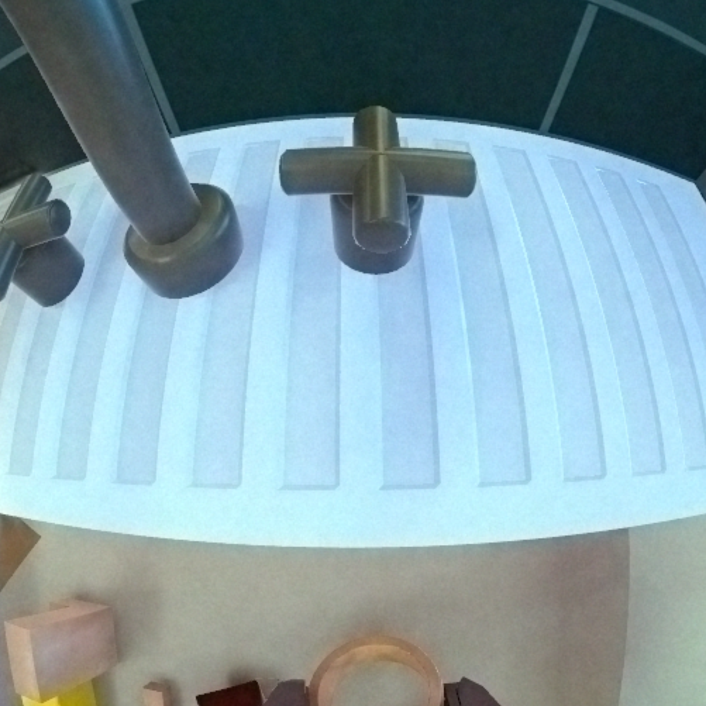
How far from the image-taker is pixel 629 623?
0.400 ft

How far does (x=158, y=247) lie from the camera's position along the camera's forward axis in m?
0.072

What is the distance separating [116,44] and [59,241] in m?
0.058

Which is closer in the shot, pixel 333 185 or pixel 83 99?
pixel 83 99

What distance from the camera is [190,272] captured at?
0.246 ft

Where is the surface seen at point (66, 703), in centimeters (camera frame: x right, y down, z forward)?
(-12.8, 14.3, 9.0)

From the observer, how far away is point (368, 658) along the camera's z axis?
103mm

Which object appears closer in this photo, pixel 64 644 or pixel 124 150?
pixel 124 150

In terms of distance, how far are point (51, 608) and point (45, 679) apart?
0.049 m

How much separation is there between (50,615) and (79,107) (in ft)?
0.548

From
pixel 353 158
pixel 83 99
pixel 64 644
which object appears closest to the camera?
pixel 83 99

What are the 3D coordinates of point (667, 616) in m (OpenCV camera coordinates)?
(0.130, 0.100, 0.100)

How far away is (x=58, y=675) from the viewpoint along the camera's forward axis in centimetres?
8.1

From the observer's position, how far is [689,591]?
0.093m

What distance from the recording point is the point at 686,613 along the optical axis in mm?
90

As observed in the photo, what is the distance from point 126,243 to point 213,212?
2.1 cm

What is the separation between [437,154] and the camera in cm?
6.3

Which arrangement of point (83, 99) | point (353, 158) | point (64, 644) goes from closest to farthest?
point (83, 99)
point (353, 158)
point (64, 644)

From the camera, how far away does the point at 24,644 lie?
7.6 centimetres

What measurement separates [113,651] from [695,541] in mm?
250

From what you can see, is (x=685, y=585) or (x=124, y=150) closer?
(x=124, y=150)

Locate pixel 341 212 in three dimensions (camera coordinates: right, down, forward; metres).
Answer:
(-0.002, -0.026, 0.070)
